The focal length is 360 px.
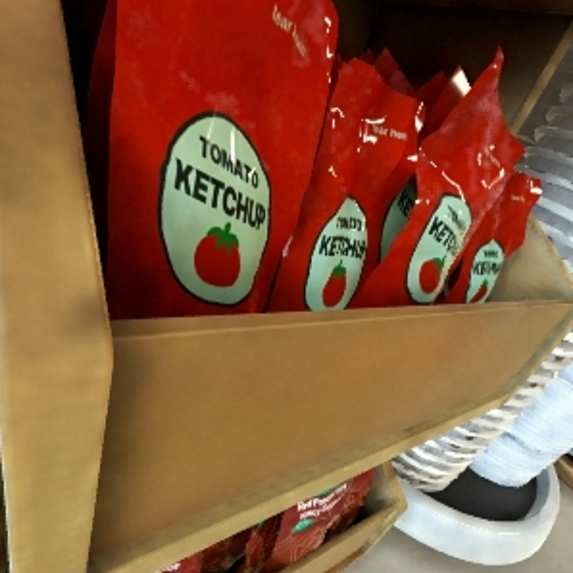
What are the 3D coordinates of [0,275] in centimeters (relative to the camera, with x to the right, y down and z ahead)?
(-2.2, -0.1, 2.9)

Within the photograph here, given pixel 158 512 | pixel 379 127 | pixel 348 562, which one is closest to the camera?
pixel 158 512

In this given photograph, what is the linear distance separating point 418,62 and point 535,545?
29.6 cm

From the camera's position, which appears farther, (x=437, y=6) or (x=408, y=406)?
(x=437, y=6)

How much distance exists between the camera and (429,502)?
0.212m

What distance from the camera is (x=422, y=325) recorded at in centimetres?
6.7

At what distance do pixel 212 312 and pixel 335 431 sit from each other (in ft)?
0.117

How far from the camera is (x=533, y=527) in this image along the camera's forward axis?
0.735ft

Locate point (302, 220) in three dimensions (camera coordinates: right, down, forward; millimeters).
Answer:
(3, -13, 74)

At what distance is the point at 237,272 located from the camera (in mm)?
65

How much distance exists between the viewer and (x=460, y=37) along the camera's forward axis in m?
0.162

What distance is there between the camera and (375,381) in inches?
2.77

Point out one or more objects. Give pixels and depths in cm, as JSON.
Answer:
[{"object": "ketchup sachet", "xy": [195, 225], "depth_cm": 5.5}]

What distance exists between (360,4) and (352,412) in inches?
7.98

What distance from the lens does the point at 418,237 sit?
0.279ft

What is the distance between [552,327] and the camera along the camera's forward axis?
0.128 m

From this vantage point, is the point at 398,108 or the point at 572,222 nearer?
the point at 398,108

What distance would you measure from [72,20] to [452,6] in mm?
151
